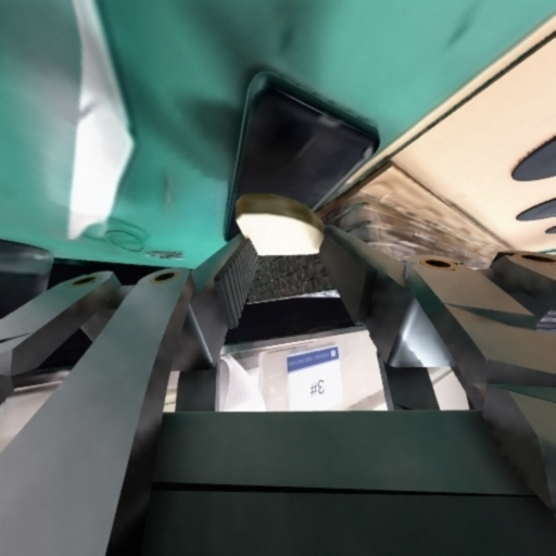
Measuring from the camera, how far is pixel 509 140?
0.099 meters

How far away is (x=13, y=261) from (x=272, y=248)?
1.135 ft

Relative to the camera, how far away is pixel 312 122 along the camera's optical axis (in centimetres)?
8.0

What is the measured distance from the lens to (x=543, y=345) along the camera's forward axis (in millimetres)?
17

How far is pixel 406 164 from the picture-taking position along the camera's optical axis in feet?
0.372

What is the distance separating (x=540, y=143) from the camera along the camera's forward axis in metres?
0.102

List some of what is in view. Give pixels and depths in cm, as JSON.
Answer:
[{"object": "black disc", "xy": [551, 211], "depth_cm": 17.0}, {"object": "beige board", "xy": [506, 113], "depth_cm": 8.5}]

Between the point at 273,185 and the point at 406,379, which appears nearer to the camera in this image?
the point at 406,379

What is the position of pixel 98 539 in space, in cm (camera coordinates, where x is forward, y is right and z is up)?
(0.9, -1.0, -1.4)

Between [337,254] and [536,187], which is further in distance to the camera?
[536,187]

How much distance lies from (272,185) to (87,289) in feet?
0.382

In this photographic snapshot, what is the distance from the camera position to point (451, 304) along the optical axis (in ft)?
0.075

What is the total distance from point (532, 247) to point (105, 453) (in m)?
0.561

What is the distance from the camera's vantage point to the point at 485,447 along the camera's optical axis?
0.045 ft

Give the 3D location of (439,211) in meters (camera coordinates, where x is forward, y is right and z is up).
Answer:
(0.161, 0.160, 0.066)

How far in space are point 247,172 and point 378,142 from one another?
0.079 metres

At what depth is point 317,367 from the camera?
0.505 meters
